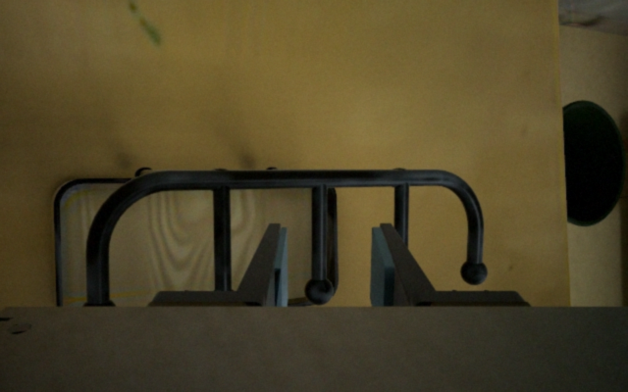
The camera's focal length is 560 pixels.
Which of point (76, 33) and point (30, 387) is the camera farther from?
point (76, 33)
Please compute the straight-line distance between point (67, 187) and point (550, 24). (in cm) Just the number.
50.3
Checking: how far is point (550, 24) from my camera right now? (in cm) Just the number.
58.9
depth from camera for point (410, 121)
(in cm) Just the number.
50.3
